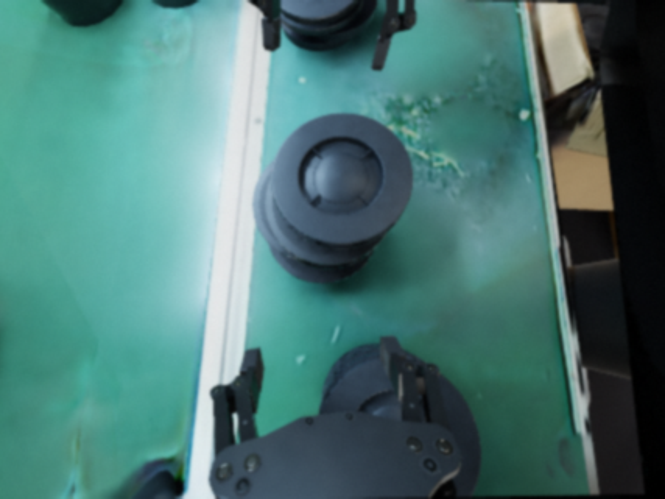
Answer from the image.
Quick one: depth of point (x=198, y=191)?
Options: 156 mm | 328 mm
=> 328 mm
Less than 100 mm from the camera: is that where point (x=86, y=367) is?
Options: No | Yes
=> No
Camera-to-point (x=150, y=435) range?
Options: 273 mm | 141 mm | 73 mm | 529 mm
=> 273 mm
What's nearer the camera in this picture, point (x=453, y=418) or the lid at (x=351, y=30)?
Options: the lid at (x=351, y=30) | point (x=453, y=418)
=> point (x=453, y=418)
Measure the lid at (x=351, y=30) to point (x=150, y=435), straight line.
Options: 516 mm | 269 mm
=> 516 mm
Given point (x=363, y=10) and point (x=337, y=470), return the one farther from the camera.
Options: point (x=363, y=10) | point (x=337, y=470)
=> point (x=363, y=10)
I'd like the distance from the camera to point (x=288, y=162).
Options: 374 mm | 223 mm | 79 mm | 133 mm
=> 223 mm
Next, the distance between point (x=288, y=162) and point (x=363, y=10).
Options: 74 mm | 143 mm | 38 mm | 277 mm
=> 277 mm
